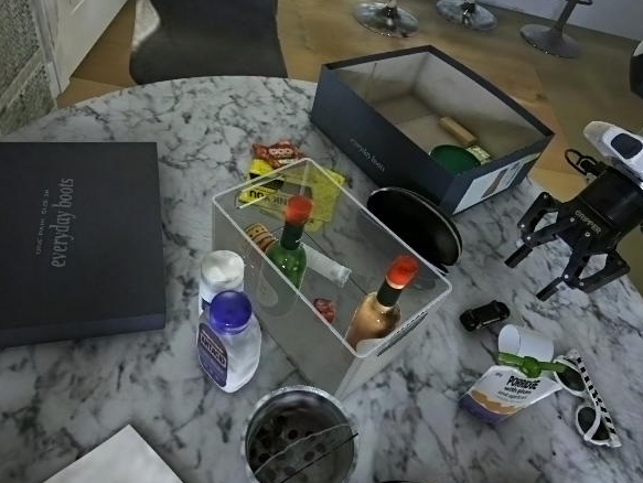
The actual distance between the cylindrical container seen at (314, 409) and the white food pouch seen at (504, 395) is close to 221mm.
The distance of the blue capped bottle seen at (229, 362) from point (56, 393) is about 191mm.
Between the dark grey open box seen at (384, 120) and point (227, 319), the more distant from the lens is the dark grey open box seen at (384, 120).
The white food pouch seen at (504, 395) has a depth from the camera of 538mm.
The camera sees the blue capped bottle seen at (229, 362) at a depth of 486mm.
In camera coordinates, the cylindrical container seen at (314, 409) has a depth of 455mm.
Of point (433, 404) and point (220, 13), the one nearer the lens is point (433, 404).
